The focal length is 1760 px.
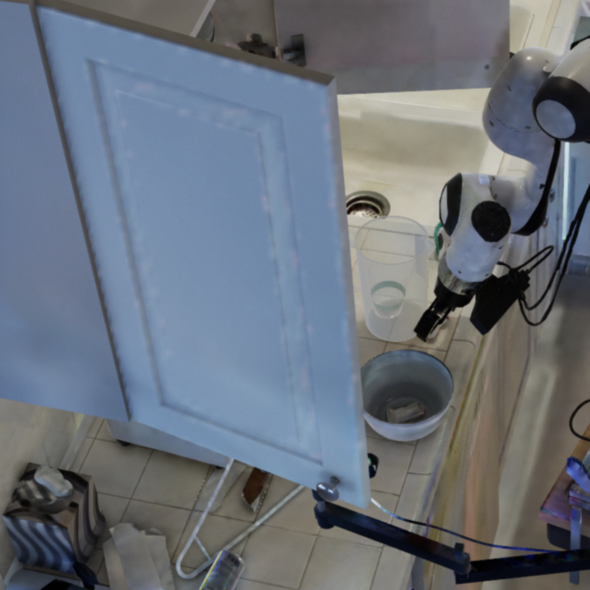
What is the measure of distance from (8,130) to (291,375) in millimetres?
465

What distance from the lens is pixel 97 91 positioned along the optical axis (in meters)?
2.029

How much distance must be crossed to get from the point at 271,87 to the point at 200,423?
67.2cm

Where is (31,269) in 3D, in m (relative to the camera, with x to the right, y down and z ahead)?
(-0.344, -0.034, 2.298)

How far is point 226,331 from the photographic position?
7.280ft

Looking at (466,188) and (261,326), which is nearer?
(261,326)

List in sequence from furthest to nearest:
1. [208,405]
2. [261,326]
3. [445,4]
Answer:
[445,4] → [208,405] → [261,326]

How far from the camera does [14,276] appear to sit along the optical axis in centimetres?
232.0

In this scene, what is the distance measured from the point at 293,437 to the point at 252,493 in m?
0.664

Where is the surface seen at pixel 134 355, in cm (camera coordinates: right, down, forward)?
(-21.7, 8.1, 236.7)

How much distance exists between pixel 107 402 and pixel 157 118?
0.589 metres

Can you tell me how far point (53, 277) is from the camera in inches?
90.43

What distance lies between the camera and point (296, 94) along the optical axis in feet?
6.089

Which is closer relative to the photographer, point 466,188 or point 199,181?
point 199,181

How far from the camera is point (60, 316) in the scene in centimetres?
235.1

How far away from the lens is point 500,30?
9.313ft

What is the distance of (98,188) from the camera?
2.148 m
